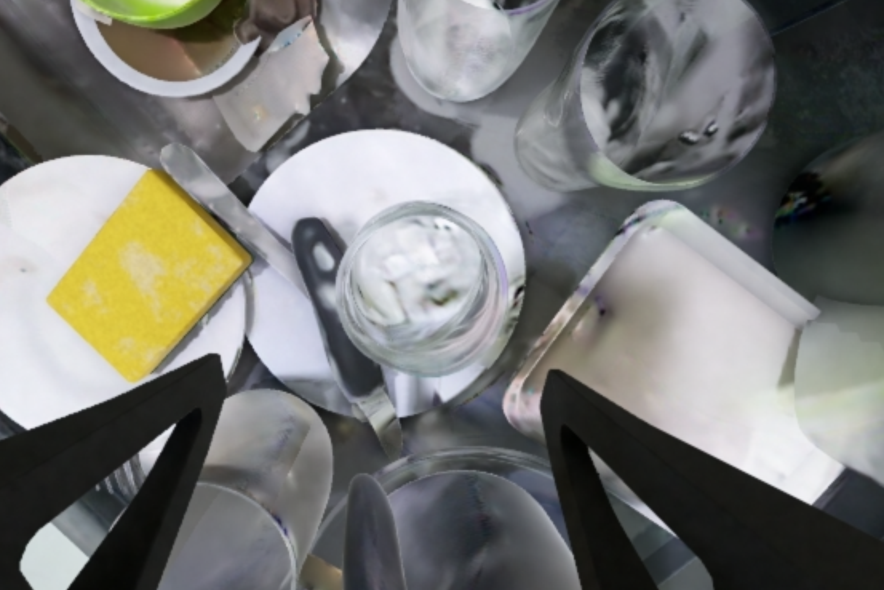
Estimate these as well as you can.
**State the lateral offset of point x=131, y=259 with respect to the gripper tips.**
151 millimetres to the left.

**Is the robot's tool lined up with the clear glass at x=395, y=263, allowing 20 millimetres of error? Answer yes or no.**
No

**Please say if point x=58, y=127 is on the left or right of the tool.**
Left for point x=58, y=127.

**For alignment with point x=811, y=421, would you move the gripper left or right?**
Right, as far as I can tell.

**How far does the TCP still need to travel forward to reach the level of point x=131, y=259?**
Looks like 125 millimetres.

**Find how much point x=811, y=421 is above or below the end effector axis, per the wrist camera.**
A correction of 93 millimetres down.

**The clear glass at x=395, y=263 — how far ahead of the fingertips along the approach axis?**
Roughly 154 millimetres.

**Moving forward 100 millimetres along where it's aimed, does the hand stay short of point x=58, y=127? Answer yes or no.**
Yes

